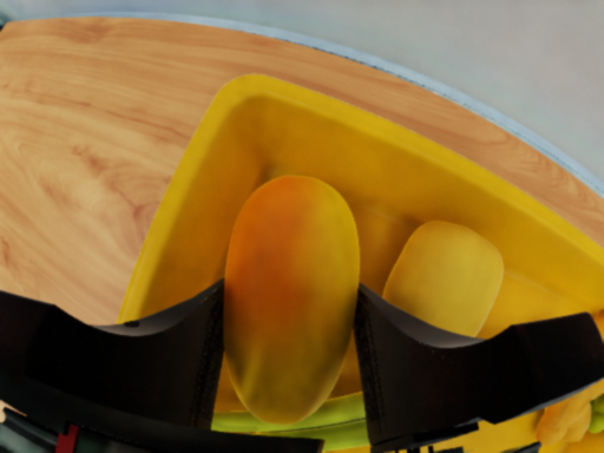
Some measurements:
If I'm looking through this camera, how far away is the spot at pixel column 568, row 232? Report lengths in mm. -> 114 millimetres
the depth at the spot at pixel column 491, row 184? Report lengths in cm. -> 11.6 centimetres
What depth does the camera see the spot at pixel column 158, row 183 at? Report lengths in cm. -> 18.3 centimetres
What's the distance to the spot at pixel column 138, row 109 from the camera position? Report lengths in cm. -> 19.0 centimetres
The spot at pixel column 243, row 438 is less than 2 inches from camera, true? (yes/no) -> yes
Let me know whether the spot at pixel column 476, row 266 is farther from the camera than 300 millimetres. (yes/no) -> no
